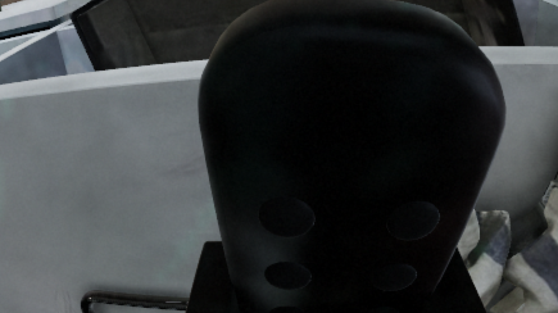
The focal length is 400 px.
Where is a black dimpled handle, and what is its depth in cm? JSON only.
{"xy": [331, 221], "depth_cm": 5.0}
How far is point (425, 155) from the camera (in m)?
0.044
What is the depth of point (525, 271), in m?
0.180
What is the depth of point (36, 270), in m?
0.255
